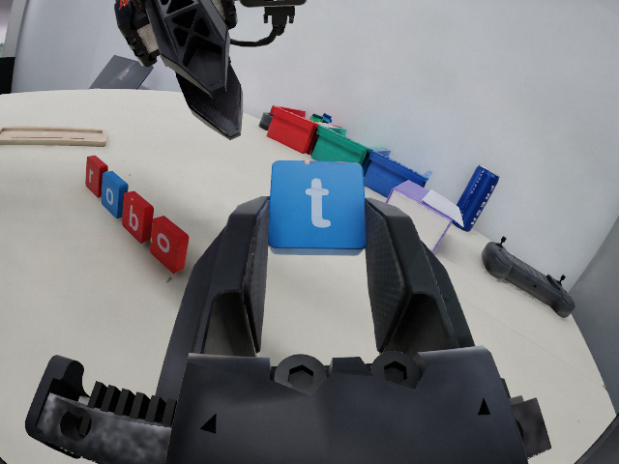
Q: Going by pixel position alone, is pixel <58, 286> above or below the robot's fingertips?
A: Below
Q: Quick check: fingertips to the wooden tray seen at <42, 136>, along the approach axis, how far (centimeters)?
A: 21.5
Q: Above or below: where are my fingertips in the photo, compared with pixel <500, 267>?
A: Above
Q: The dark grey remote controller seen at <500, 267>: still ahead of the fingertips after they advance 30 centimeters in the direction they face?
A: No
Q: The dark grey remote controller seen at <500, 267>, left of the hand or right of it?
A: right
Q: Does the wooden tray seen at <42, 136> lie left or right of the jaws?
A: left
